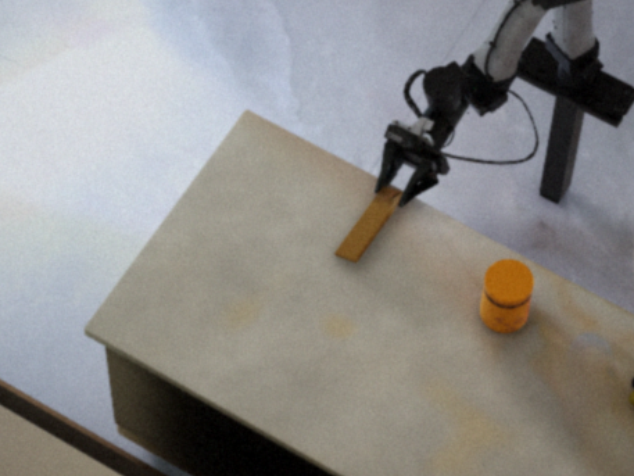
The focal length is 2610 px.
- What's the camera's distance to the spot at [15, 392] (feet)? A rough figure will do. Format: JSON
- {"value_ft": 15}
- I want to know how far the spot at [529, 289] is from the camera. [feet] A rough figure will do. Format: JSON
- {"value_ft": 13}
- Less than 30 feet from the camera: is that where the orange nut jar at [511, 317] is? Format: JSON
- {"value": true}
- What is the distance between the orange nut jar at [511, 317] and the thin rectangular slab at [391, 200], measured point to point (feet)? A rough figure will do. Format: JSON
- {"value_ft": 1}
- camera to the thin rectangular slab at [391, 200] distance pls
[feet] A rough figure will do. Format: JSON
- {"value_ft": 14}
- How far from the camera would you say the spot at [214, 417] is (feet)? A rough figure will do. Format: JSON
- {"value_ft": 14}
- Please report the distance between the lens and the spot at [577, 27]. [feet] A rough figure will do. Format: JSON
- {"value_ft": 14}
- Checking: how far is the spot at [572, 67] from my camera right now (feet)? A rough figure will do. Format: JSON
- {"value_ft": 14}
